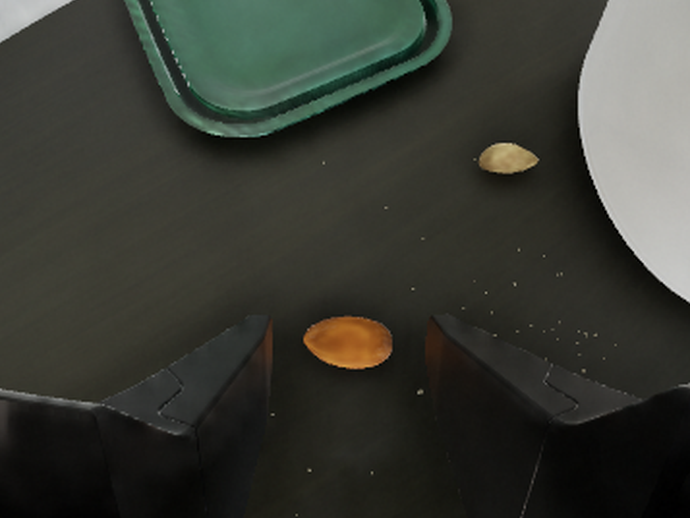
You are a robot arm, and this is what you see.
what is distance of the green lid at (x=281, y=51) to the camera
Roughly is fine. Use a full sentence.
The green lid at (x=281, y=51) appears at a camera distance of 15 cm.

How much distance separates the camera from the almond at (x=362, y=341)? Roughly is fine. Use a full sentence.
From where the picture was taken, the almond at (x=362, y=341) is about 12 cm away.

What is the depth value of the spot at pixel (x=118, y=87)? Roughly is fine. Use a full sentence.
The camera sees the spot at pixel (x=118, y=87) at a depth of 15 cm.

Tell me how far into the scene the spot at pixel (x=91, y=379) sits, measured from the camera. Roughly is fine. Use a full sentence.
The camera's distance to the spot at pixel (x=91, y=379) comes out to 12 cm.

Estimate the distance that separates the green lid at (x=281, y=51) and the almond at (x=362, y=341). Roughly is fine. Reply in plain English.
Straight-line distance, the green lid at (x=281, y=51) to the almond at (x=362, y=341): 9 cm.

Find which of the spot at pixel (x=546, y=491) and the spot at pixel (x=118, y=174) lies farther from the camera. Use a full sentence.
Given the spot at pixel (x=546, y=491) and the spot at pixel (x=118, y=174), the farther one from the lens is the spot at pixel (x=118, y=174).

